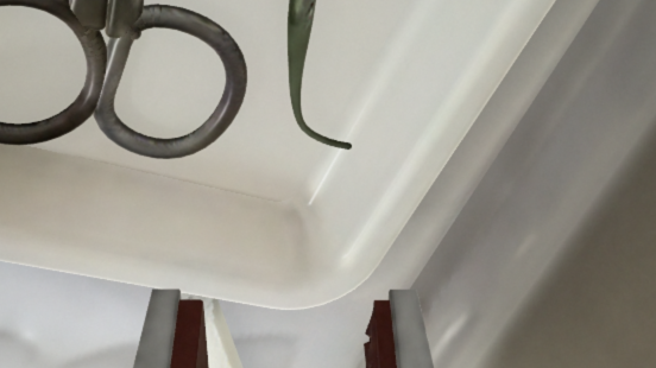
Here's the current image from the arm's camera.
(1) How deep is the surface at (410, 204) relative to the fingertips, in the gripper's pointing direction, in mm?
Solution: 42 millimetres
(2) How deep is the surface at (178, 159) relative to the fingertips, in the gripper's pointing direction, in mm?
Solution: 46 millimetres
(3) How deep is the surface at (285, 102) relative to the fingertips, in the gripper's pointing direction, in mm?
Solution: 49 millimetres
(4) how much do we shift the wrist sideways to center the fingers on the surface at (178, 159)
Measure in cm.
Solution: left by 1.8 centimetres
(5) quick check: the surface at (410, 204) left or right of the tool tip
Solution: right
